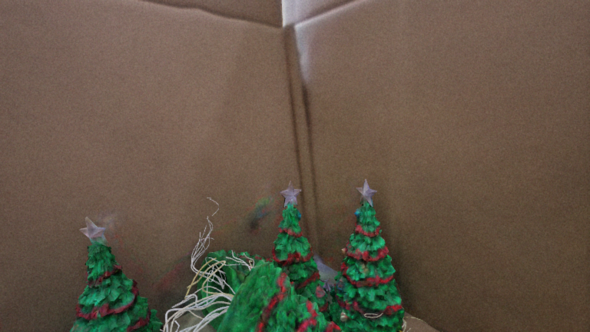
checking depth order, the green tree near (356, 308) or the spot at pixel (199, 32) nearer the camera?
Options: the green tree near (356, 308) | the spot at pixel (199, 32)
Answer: the green tree near (356, 308)
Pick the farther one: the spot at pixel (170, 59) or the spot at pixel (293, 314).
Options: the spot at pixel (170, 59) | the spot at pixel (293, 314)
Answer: the spot at pixel (170, 59)
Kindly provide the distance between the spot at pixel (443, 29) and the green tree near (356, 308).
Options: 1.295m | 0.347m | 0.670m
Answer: 0.347m
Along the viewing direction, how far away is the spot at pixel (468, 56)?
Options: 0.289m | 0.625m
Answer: 0.289m
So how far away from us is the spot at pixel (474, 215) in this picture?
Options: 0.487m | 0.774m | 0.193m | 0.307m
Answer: 0.307m
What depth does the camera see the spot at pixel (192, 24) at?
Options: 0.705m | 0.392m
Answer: 0.392m
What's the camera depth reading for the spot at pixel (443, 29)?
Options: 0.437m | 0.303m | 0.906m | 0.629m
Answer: 0.303m
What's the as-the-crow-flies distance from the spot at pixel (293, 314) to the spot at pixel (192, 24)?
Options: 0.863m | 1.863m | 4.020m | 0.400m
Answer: 0.400m
